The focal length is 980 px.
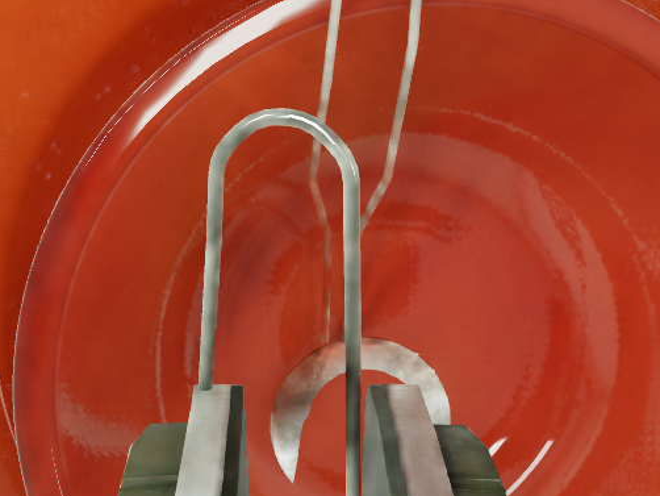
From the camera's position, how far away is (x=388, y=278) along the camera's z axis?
0.815 feet

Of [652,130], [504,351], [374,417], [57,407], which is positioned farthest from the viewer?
[504,351]

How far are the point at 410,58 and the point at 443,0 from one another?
1.2 centimetres

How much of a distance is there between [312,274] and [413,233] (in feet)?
0.090

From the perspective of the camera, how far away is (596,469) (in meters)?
0.246

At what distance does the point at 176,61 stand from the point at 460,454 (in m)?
0.100

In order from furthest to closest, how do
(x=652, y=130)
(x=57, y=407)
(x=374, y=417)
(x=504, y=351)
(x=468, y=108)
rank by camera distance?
(x=504, y=351), (x=468, y=108), (x=652, y=130), (x=57, y=407), (x=374, y=417)

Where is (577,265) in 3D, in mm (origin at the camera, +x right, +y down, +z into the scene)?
(62, 4, 249)

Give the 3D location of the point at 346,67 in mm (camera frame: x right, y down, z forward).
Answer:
(3, -39, 213)

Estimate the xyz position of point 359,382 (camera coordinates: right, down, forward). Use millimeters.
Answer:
(4, 17, 121)

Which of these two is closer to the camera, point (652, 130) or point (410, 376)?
point (652, 130)

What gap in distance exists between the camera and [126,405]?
0.219 m

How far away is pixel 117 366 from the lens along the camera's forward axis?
21.6 cm

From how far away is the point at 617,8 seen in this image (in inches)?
7.53

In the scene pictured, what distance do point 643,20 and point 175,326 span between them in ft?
0.405

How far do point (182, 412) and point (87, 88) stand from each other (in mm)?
82

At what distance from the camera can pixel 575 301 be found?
0.252 m

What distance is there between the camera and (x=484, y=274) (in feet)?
0.827

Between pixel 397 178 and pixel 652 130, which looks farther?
pixel 397 178

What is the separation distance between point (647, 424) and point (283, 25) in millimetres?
132

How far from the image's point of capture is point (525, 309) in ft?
0.832

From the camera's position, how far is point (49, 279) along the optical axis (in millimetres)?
183

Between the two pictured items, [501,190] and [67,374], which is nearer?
[67,374]
